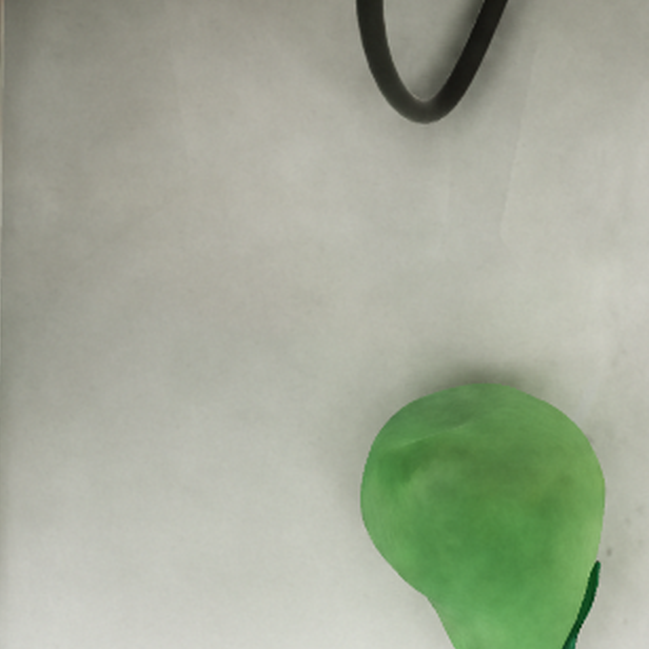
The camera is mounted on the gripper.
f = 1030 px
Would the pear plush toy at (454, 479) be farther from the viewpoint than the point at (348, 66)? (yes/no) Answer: No.
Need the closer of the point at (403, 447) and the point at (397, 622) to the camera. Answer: point at (403, 447)
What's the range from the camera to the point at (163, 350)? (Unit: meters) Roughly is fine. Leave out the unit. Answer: 0.30
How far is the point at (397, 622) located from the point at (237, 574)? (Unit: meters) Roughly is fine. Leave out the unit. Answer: 0.05
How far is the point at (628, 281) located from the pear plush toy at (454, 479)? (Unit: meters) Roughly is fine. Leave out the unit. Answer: 0.09
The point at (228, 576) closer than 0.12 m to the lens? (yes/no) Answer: No.
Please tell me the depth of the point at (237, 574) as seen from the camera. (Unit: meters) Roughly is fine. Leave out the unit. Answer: 0.30
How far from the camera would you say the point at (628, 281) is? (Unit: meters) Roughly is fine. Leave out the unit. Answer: 0.28
